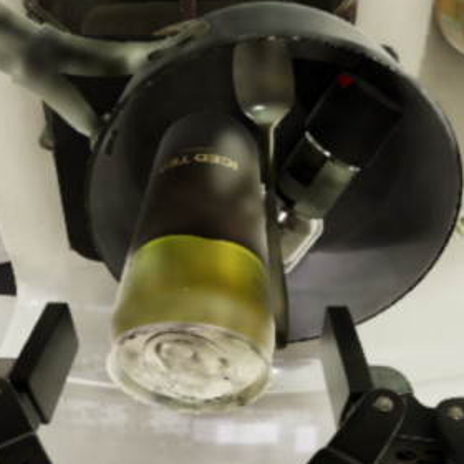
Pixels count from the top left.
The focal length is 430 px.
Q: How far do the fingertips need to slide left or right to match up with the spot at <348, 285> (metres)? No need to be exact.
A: right: 0.08 m
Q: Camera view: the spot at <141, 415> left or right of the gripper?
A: left
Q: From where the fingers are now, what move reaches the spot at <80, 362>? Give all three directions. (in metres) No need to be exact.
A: left: 0.12 m, down: 0.17 m, forward: 0.13 m
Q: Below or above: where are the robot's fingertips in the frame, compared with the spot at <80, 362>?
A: above
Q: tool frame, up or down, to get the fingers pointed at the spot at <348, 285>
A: down
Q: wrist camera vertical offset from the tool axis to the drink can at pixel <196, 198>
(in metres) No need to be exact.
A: up: 0.03 m
